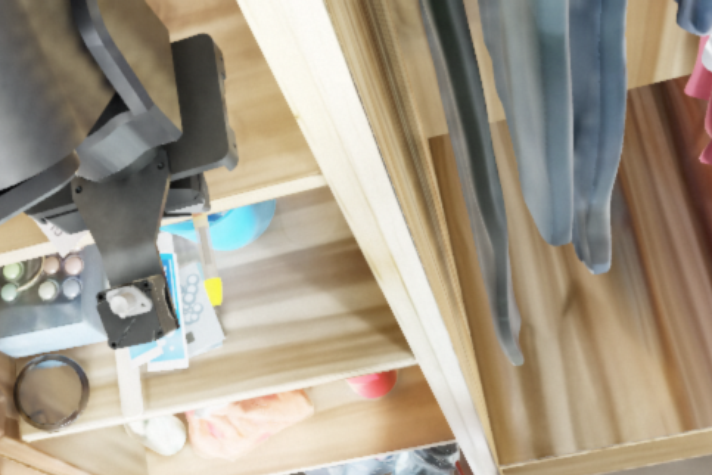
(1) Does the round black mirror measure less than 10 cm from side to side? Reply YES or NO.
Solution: YES
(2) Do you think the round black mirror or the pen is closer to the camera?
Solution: The pen, it seems.
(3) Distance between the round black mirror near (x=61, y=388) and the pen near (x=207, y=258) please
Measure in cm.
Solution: 48.9 cm or so.
